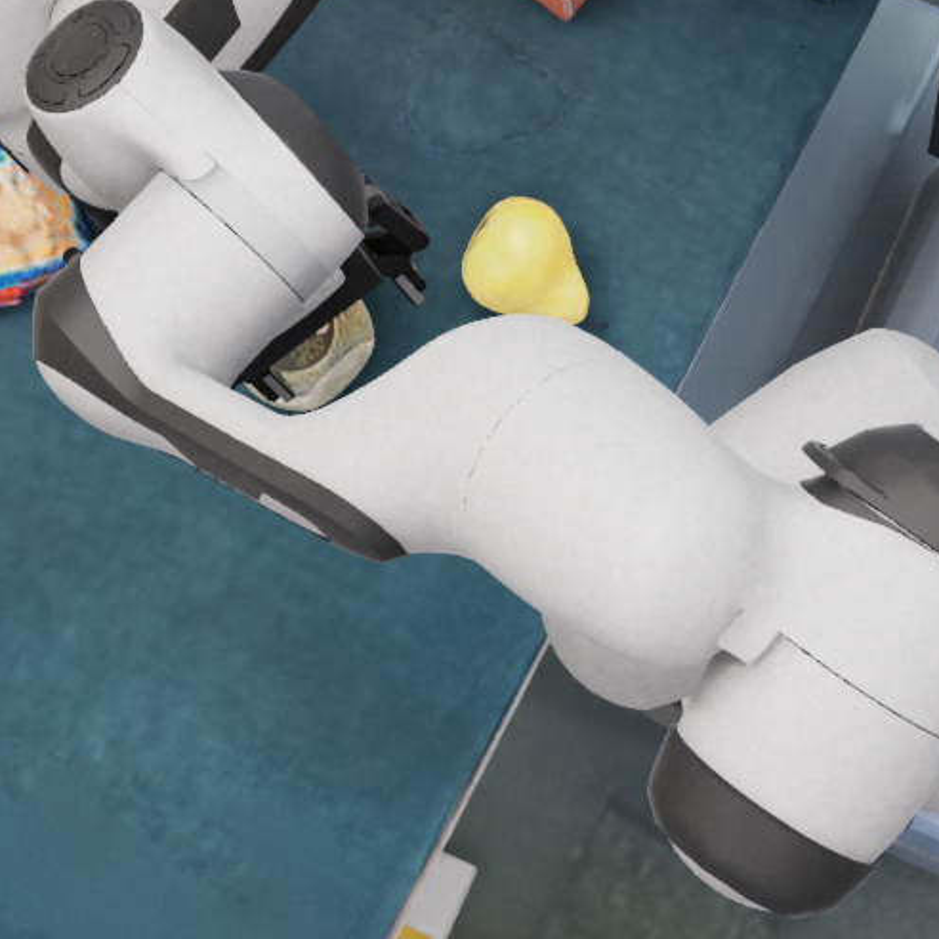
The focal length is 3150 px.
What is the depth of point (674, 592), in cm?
126.9
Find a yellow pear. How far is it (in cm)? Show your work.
Pixel: (518, 243)
Opposite edges: (475, 299), (573, 255)
Apparent size = √((573 - 475)² + (299 - 255)²) = 107 px
Actual size ≈ 6.9 cm
Distance = focal length × actual size / apparent size = 3150 × 6.9 / 107 = 203.1 cm
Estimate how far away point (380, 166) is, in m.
2.09
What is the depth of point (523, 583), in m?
1.31
